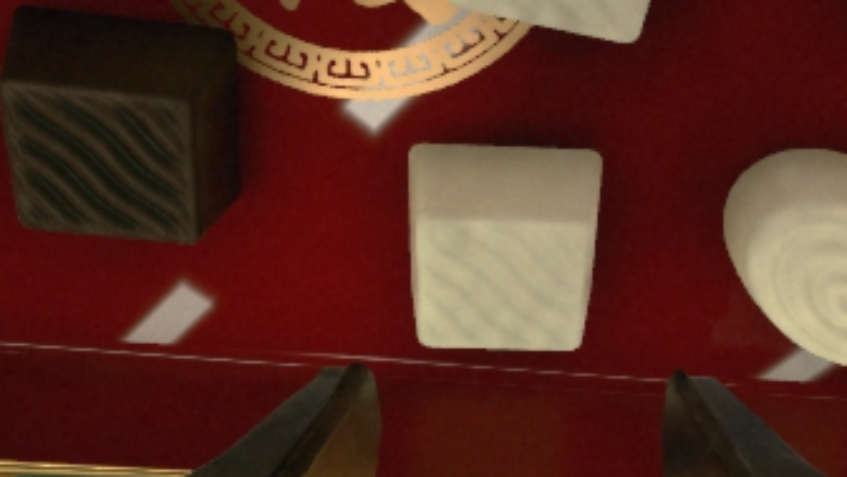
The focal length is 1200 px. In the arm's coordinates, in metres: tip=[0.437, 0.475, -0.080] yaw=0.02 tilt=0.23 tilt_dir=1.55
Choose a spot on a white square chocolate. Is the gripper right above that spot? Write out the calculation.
White square chocolate: at (520, 235)
Spot straight below the gripper: (517, 268)
Error right in the picture: about 0.001 m
Error up in the picture: about 0.006 m
Picture right, in the arm's axes = (cos(yaw), sin(yaw)) = (cos(0.02), sin(0.02)) = (1.000, 0.020)
Picture up, in the arm's axes = (-sin(yaw), cos(yaw)) = (-0.020, 1.000)
Move = error right * picture right + error up * picture up = 0.001 * (1.000, 0.020) + 0.006 * (-0.020, 1.000) = (0.001, 0.006) m
New position = tip + move = (0.437, 0.475) + (0.001, 0.006) = (0.438, 0.481) m
Length of the move = sqrt(0.001^2 + 0.006^2) = 0.006 m
Lined up (within 0.02 m)? 0.006 < 0.02, so yes
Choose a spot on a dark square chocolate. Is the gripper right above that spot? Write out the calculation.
Dark square chocolate: at (114, 97)
Spot straight below the gripper: (517, 268)
Error right in the picture: about -0.049 m
Error up in the picture: about 0.025 m
Picture right, in the arm's axes = (cos(yaw), sin(yaw)) = (cos(0.02), sin(0.02)) = (1.000, 0.020)
Picture up, in the arm's axes = (-sin(yaw), cos(yaw)) = (-0.020, 1.000)
Move = error right * picture right + error up * picture up = -0.049 * (1.000, 0.020) + 0.025 * (-0.020, 1.000) = (-0.050, 0.024) m
New position = tip + move = (0.437, 0.475) + (-0.050, 0.024) = (0.387, 0.499) m
Length of the move = sqrt((-0.050)^2 + 0.024^2) = 0.055 m
Lined up (within 0.02 m)? 0.055 >= 0.02, so no
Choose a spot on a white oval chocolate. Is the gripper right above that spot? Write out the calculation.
White oval chocolate: at (823, 248)
Spot straight below the gripper: (517, 268)
Error right in the picture: about 0.042 m
Error up in the picture: about 0.002 m
Picture right, in the arm's axes = (cos(yaw), sin(yaw)) = (cos(0.02), sin(0.02)) = (1.000, 0.020)
Picture up, in the arm's axes = (-sin(yaw), cos(yaw)) = (-0.020, 1.000)
Move = error right * picture right + error up * picture up = 0.042 * (1.000, 0.020) + 0.002 * (-0.020, 1.000) = (0.042, 0.003) m
New position = tip + move = (0.437, 0.475) + (0.042, 0.003) = (0.479, 0.478) m
Length of the move = sqrt(0.042^2 + 0.003^2) = 0.042 m
Lined up (within 0.02 m)? 0.042 >= 0.02, so no
